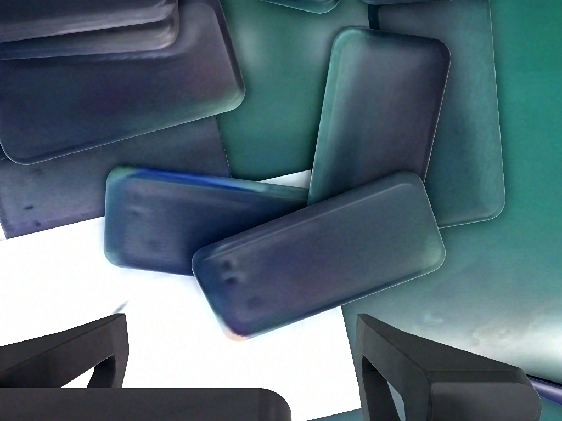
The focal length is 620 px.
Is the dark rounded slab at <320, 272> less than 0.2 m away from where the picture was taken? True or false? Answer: false
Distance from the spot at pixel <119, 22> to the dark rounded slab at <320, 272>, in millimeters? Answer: 146 mm
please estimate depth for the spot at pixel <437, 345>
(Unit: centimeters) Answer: 13.5 cm
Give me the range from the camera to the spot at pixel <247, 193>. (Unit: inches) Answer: 12.0 in
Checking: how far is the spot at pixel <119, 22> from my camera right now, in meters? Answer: 0.257 m
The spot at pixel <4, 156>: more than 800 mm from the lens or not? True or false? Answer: false
